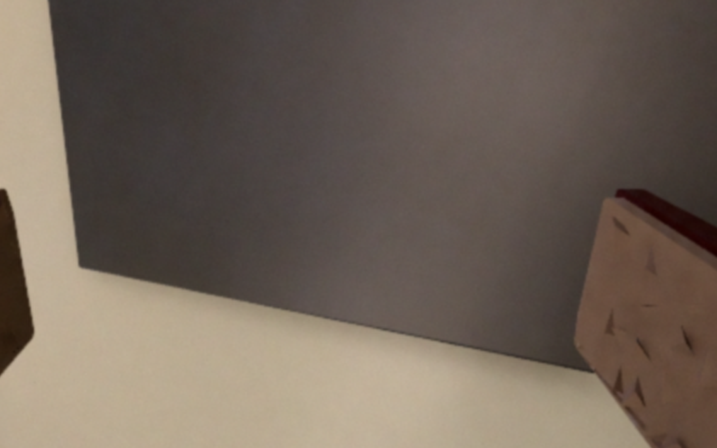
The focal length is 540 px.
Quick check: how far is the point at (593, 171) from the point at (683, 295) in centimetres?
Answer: 7.9cm
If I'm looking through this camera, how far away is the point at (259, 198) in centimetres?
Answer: 19.2cm
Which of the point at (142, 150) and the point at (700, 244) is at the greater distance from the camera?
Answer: The point at (142, 150)
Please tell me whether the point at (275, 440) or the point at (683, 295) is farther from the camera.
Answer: The point at (275, 440)
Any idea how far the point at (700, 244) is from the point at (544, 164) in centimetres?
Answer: 8.0cm
